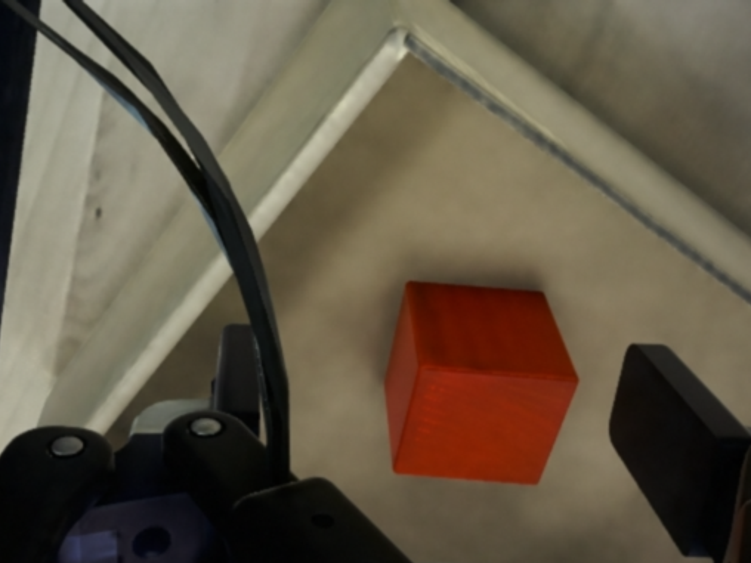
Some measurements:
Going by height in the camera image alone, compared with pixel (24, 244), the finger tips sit lower.
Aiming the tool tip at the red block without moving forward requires 1.3 in to the right and 2.4 in down.
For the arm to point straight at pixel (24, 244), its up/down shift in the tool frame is 1.0 in down.
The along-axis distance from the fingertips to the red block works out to 3.6 in.
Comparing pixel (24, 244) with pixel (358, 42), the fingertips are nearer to pixel (358, 42).
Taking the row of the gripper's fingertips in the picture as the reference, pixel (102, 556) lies below it.
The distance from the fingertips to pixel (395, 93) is 5.0 in.
